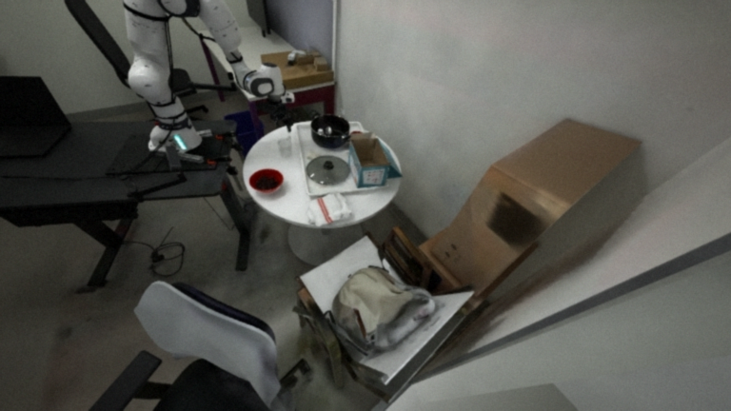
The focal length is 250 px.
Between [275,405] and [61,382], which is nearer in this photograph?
[275,405]

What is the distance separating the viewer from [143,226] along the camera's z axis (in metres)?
1.903

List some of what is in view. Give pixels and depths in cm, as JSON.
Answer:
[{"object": "tall carton", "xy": [563, 153], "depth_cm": 78.0}, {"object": "black cooking pot", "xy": [330, 121], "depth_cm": 166.5}, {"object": "backpack", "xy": [401, 307], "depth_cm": 90.7}, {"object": "grey office chair", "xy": [233, 346], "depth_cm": 61.5}]

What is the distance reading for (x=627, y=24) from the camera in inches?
30.36

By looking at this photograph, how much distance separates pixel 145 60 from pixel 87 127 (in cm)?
75.2

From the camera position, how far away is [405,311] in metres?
0.888

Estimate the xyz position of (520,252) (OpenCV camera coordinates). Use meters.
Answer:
(0.478, 0.146, 0.773)

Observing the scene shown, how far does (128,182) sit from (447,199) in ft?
5.412

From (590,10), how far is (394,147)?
4.040 feet

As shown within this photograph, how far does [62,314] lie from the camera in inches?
58.19

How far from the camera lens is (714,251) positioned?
0.997 ft

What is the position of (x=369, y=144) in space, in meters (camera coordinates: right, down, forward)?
(0.025, -0.355, 1.446)

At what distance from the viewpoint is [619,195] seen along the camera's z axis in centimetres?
94.5

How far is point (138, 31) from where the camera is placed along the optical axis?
864 millimetres

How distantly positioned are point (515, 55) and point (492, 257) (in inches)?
33.27

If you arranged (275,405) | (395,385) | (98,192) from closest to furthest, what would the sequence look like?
(275,405) < (395,385) < (98,192)

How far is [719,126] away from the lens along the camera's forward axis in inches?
27.88

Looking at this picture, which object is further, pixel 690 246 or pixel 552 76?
pixel 552 76
